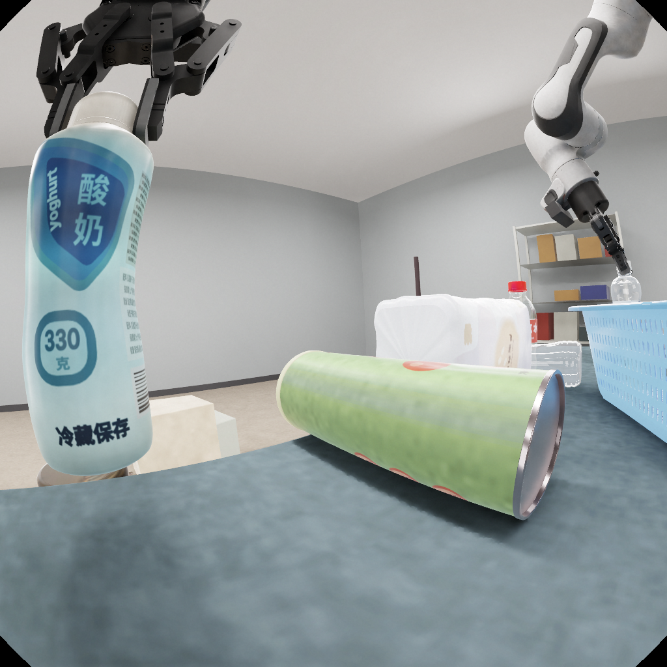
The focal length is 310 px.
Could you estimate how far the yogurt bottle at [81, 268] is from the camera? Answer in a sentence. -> From the lens, the yogurt bottle at [81, 268] is about 86 mm away.
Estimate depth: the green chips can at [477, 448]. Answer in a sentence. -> The depth of the green chips can at [477, 448] is 108 mm.
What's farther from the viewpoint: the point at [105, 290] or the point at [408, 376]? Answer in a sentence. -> Depth comparison of the point at [105, 290] and the point at [408, 376]: the farther is the point at [408, 376].
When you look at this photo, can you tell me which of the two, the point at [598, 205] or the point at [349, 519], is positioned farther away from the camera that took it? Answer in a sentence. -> Of the point at [598, 205] and the point at [349, 519], the more remote from the camera is the point at [598, 205].
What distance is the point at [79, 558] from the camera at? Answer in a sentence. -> The point at [79, 558] appears at a camera distance of 76 mm.
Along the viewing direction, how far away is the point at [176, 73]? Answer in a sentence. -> Looking through the camera, the point at [176, 73] is about 110 mm away.
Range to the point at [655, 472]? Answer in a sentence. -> The point at [655, 472] is at a depth of 98 mm.
